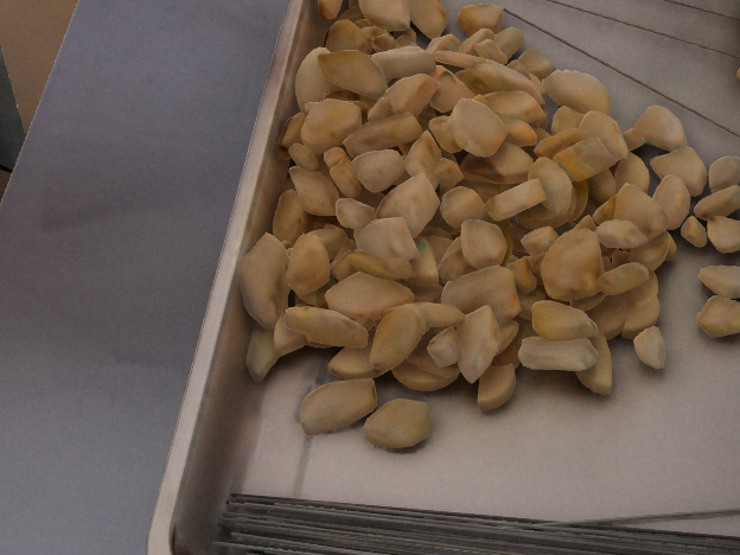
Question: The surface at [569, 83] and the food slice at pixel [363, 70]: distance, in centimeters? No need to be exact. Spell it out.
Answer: Thirteen centimetres

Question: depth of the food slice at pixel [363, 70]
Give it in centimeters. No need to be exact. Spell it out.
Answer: Eighty-eight centimetres

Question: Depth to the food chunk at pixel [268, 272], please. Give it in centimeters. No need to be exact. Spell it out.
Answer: Eighty-three centimetres

